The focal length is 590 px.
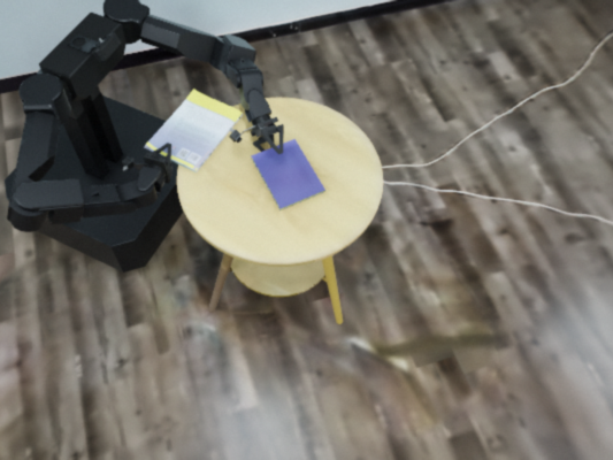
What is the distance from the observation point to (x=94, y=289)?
2.317m

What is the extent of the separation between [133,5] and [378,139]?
4.268 feet

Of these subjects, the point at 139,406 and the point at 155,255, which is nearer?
the point at 139,406

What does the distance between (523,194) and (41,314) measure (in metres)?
2.069

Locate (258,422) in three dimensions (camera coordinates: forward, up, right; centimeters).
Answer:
(207.6, -67.9, -17.1)

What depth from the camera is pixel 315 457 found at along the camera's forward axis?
2.024 metres

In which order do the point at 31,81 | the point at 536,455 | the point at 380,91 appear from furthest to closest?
the point at 380,91, the point at 536,455, the point at 31,81

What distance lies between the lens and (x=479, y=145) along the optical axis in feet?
9.067

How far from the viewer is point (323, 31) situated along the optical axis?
313.5 centimetres

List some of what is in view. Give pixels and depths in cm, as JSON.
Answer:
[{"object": "blue booklet", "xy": [284, 184], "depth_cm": 170.4}]

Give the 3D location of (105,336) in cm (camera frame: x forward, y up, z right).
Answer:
(221.8, -40.5, -76.5)

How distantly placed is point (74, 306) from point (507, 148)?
6.602 feet

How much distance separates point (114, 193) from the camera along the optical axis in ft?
5.327

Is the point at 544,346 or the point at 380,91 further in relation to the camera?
the point at 380,91

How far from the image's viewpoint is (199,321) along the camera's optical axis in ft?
7.426

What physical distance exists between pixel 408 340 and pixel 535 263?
64.4 cm

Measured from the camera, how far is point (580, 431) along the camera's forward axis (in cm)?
210.5

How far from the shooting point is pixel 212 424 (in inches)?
81.30
